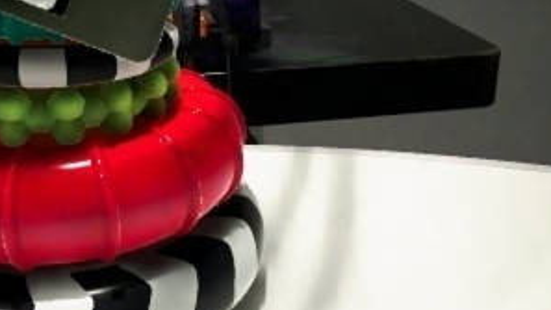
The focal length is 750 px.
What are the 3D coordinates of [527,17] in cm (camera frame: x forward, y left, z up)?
(145.2, -47.3, 25.8)

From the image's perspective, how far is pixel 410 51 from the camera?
50.4 cm

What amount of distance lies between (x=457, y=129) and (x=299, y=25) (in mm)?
1096

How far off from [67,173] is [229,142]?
0.043m

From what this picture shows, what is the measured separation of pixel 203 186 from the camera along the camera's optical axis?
6.76 inches

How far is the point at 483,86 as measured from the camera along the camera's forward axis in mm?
505

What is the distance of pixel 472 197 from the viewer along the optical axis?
10.13 inches

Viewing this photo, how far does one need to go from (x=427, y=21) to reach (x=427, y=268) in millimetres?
397

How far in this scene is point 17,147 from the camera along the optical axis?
6.25 inches

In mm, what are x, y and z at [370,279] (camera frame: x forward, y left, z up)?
(210, -26, -34)

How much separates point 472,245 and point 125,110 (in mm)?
115

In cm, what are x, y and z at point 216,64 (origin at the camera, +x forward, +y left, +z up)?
(48.1, 3.8, 5.8)

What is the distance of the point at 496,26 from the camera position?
1.493 m

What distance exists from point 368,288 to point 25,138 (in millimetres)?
100

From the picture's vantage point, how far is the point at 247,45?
1.435ft

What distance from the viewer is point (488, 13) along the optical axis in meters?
1.493

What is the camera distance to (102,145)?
162 mm
